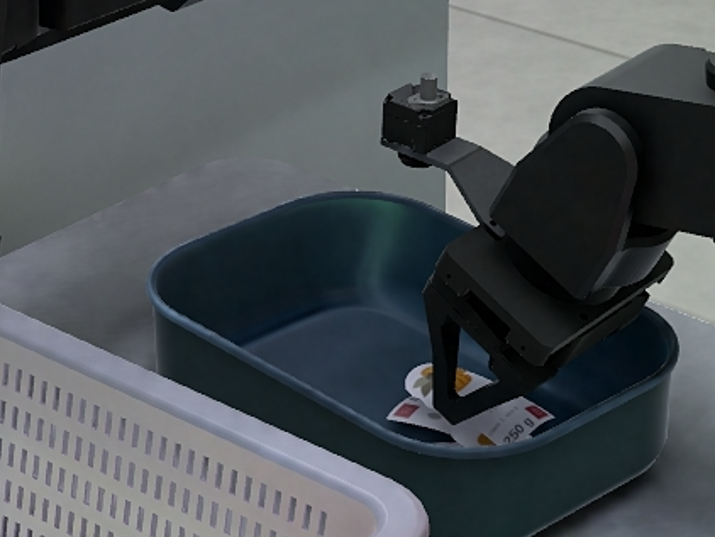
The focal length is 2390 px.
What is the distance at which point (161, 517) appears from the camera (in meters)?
0.959

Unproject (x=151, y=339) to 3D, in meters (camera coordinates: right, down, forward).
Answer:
(-0.104, 0.036, 1.212)

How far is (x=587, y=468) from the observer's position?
1044 millimetres

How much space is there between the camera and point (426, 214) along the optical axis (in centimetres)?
120.2

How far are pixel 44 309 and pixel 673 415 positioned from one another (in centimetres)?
33.1

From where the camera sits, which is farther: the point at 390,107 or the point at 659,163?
the point at 390,107

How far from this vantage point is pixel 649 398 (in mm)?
1058

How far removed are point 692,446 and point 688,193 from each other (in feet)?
0.667

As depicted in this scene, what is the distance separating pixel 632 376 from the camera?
3.686ft

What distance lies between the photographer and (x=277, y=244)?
3.957 ft

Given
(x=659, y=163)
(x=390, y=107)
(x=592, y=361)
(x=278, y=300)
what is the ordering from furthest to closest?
(x=278, y=300) → (x=592, y=361) → (x=390, y=107) → (x=659, y=163)

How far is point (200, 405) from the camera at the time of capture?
94.6 centimetres

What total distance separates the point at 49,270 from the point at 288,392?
26.2cm

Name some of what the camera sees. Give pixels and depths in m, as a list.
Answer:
- white plastic basket (380, 514): 0.879 m

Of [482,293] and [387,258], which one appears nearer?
[482,293]

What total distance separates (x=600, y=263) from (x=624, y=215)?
0.026 metres

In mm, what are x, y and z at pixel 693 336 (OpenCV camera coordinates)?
(171, 34, 1212)

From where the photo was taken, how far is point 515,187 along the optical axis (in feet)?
3.273
